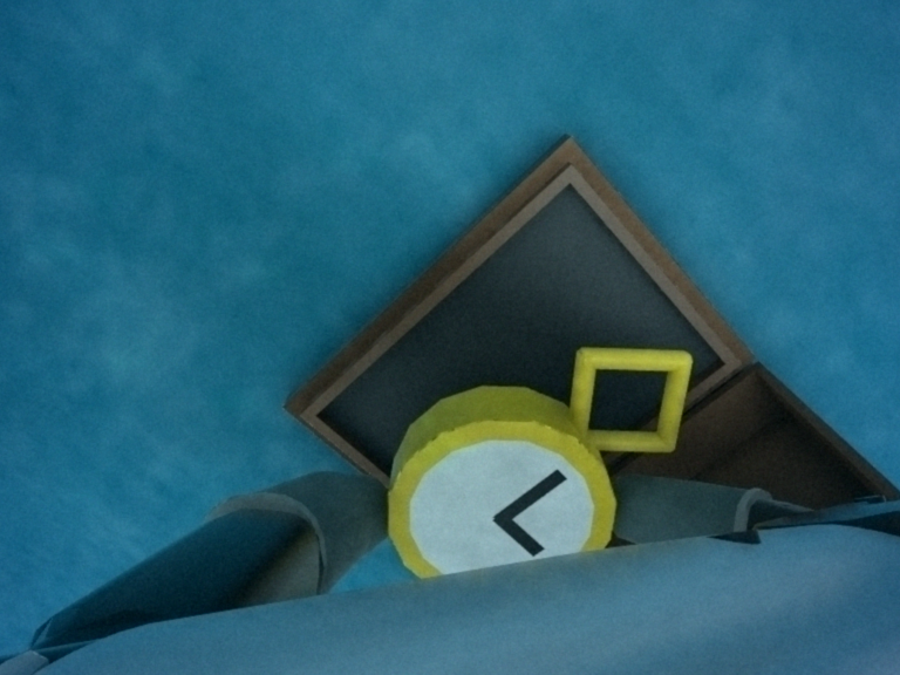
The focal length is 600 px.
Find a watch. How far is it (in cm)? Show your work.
Position in the image: (525, 464)
Endpoints: (390, 481), (677, 434)
Apparent size = sqrt((677 - 390)^2 + (481 - 434)^2) = 291 px
True size ≈ 5.8 cm
Depth = focal length * true size / apparent size = 600 * 5.8 / 291 = 12.0 cm
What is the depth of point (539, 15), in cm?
13.3
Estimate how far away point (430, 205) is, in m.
0.149
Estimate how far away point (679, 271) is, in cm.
14.7
